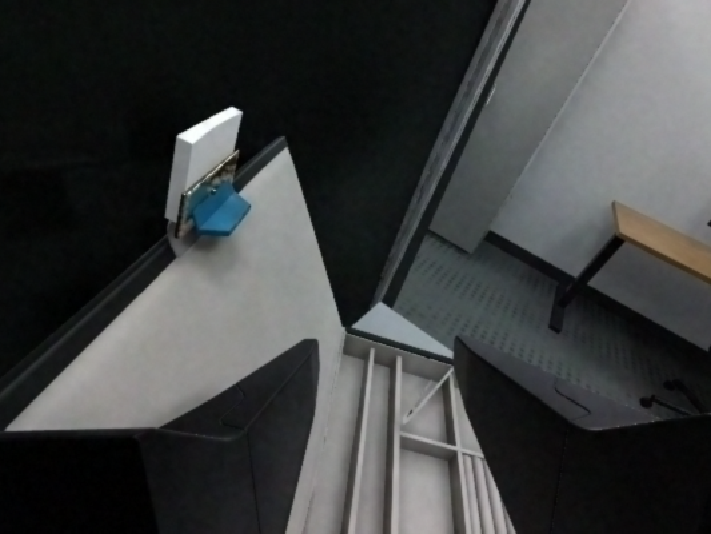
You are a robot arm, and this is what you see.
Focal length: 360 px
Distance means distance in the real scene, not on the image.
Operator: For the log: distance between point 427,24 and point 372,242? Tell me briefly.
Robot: approx 11.4 inches
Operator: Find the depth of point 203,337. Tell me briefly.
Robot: 5.4 inches.
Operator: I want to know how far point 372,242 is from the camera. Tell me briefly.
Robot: The camera is 21.8 inches from point 372,242.
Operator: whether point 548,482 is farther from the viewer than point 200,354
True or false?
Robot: False
